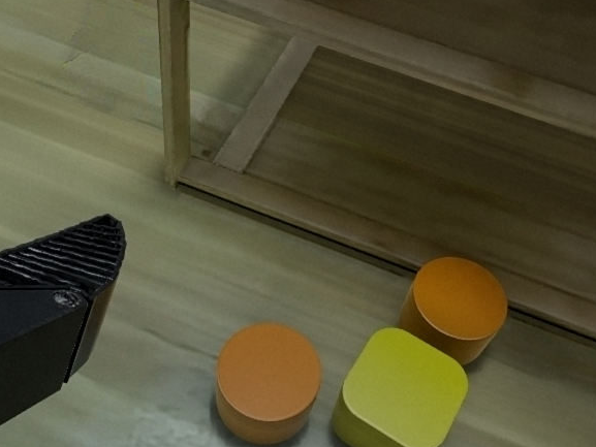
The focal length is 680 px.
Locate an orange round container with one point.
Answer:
(264, 435)

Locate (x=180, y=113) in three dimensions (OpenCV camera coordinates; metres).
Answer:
(-0.070, -0.065, 0.397)

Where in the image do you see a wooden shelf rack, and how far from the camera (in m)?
(519, 159), 0.472 m

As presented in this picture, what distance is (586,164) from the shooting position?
47.6cm

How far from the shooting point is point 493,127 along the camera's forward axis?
0.49m

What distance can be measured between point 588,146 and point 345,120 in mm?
175

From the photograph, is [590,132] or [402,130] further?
[402,130]

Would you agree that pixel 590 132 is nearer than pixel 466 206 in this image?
Yes

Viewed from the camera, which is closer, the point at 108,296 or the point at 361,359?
the point at 108,296

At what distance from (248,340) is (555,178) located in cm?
25.3

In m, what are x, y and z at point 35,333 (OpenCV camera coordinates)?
(-0.056, 0.024, 0.142)

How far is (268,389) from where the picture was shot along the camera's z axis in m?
0.33

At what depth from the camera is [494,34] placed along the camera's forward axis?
33.7cm

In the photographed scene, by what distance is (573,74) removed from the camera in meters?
0.33

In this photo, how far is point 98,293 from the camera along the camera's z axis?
16.1 centimetres

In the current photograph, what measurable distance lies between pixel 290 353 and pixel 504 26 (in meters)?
0.20

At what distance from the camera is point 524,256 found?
0.42m

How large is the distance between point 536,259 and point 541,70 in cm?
14.0

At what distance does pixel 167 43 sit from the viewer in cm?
35.4
